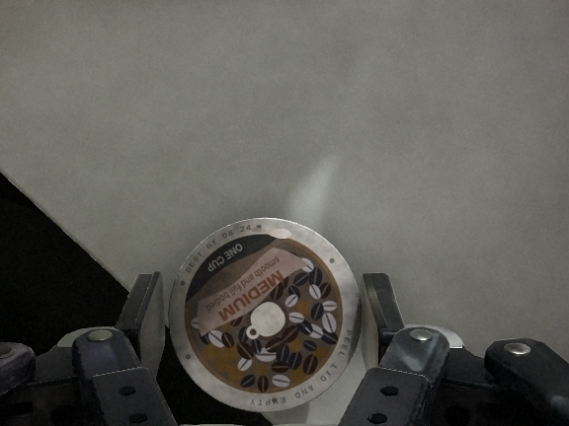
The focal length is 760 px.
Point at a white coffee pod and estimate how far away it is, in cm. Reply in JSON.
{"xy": [253, 310], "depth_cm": 19.7}
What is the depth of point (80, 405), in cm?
15.5
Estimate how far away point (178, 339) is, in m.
0.197
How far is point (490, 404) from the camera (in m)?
0.151
